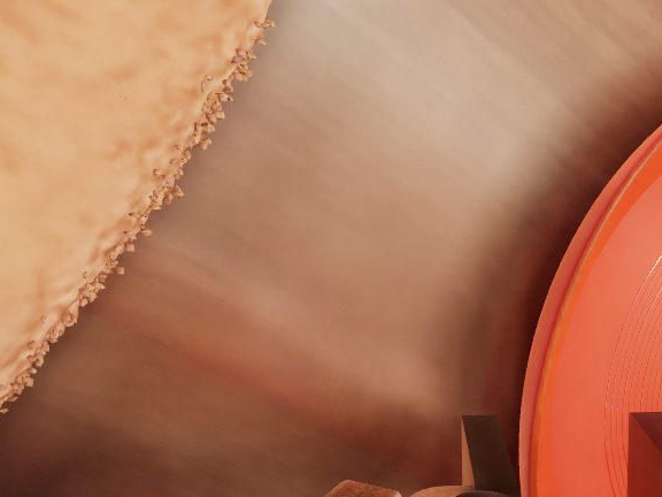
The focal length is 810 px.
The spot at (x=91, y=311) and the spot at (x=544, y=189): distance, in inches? Roughly 4.0 in in a straight line.
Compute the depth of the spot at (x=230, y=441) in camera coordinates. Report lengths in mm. Roughly 164 mm from the viewpoint.
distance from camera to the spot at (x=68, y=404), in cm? About 15.1 cm from the camera.
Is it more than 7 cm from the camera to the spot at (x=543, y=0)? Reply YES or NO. YES.
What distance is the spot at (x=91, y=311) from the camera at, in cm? About 15.1 cm.
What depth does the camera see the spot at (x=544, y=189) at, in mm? Its depth is about 183 mm.
